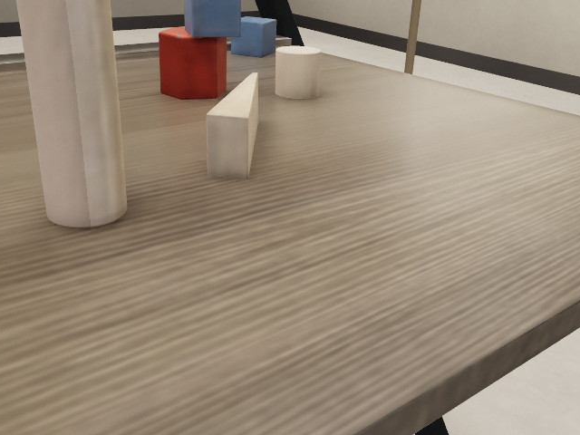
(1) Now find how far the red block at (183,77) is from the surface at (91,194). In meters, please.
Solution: Roughly 0.188 metres
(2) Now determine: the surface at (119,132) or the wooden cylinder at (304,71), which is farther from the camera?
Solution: The wooden cylinder at (304,71)
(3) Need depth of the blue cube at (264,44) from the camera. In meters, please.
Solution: Roughly 0.539 metres
